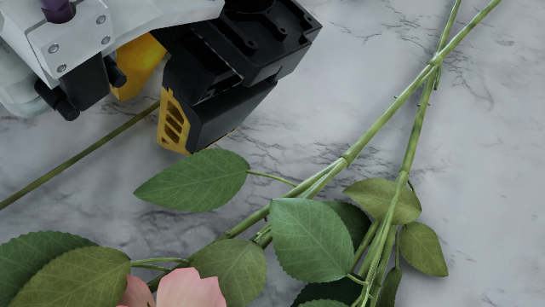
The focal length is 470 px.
Which is the closer of the two, point 125,211 or point 139,31? -> Point 139,31.
Now find how far point 139,31 is from point 347,235. -> That's roughly 12.5 cm.
Checking: how far is point 347,33 from point 138,159? -> Straight line: 16.3 cm.
Give me the direct distance from point 125,211 to point 67,247. -> Estimated: 7.3 cm.
